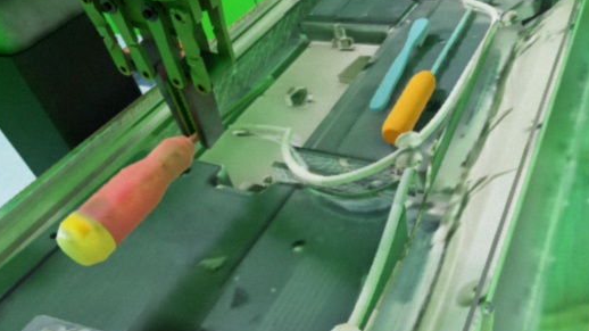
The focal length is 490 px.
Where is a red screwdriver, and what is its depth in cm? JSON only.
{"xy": [80, 230], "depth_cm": 26.6}
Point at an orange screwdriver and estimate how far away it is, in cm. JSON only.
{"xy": [405, 114], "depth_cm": 40.4}
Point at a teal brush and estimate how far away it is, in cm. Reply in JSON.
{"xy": [387, 84], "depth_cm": 46.6}
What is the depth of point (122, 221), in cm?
28.3
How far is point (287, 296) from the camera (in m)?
0.296
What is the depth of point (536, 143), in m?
0.361
